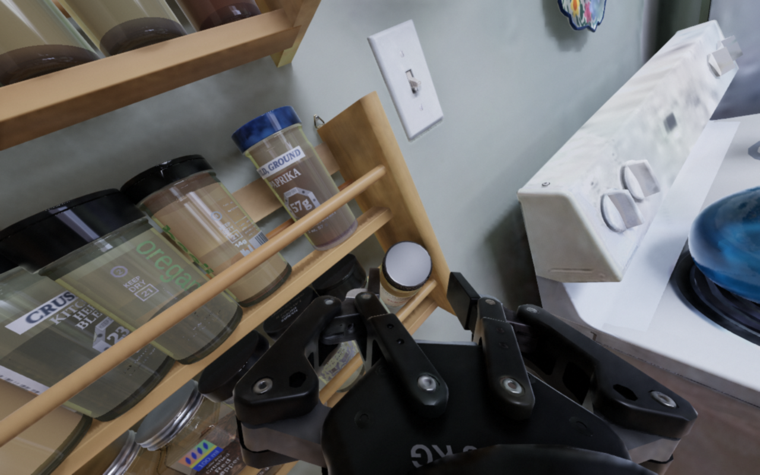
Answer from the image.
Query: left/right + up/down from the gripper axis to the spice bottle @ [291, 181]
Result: Aligning the claw with the spice bottle @ [291, 181] in the tool frame takes 8.9 cm left and 7.0 cm up.
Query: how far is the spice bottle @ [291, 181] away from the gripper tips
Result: That's about 11.5 cm.
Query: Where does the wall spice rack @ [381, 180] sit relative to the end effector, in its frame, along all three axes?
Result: The move is 2.2 cm left, 7.0 cm up and 4.9 cm forward.
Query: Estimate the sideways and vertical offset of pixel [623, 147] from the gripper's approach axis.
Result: To line the gripper up with pixel [623, 147] in its own frame, it should move 31.9 cm right and 10.8 cm up.
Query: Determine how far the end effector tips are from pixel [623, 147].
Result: I'd put it at 38.5 cm.
